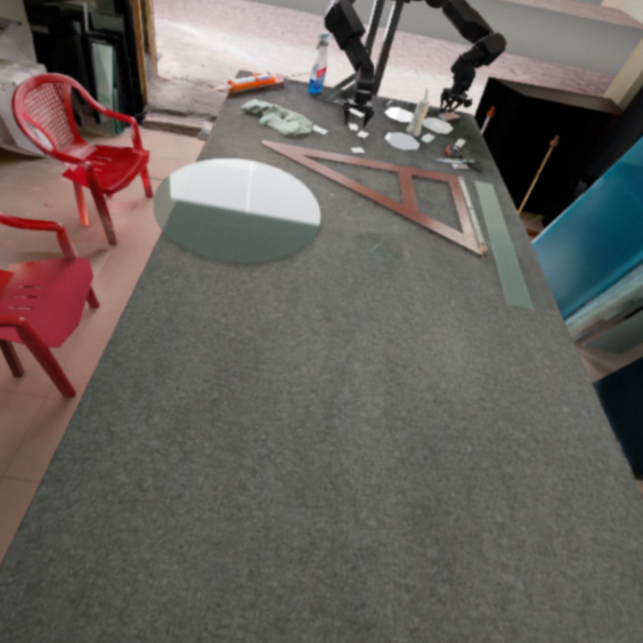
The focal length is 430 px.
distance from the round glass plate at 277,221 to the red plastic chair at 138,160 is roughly 127 centimetres
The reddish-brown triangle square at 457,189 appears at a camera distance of 167 centimetres.
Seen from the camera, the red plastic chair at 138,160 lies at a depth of 214 centimetres.
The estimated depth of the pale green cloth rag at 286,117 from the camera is 178 centimetres.
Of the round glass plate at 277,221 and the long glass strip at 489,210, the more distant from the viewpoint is the long glass strip.
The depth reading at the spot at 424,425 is 101 centimetres.
